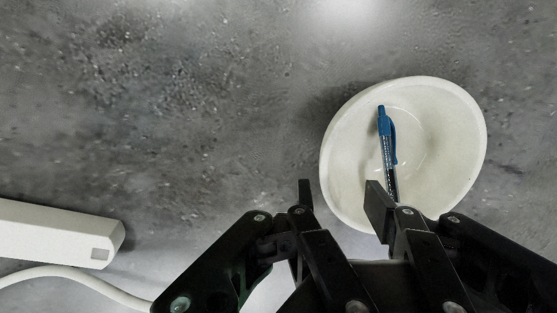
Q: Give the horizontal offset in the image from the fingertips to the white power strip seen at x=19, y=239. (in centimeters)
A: left by 25.2 cm
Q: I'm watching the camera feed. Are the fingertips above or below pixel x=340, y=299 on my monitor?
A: above
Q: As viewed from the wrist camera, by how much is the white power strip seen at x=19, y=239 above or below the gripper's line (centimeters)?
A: down by 5.6 cm
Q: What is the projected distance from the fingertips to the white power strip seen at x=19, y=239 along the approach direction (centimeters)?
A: about 3.1 cm
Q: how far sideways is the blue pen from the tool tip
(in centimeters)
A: right by 5.2 cm
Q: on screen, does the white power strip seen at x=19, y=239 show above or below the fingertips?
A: below
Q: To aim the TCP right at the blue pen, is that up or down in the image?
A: up
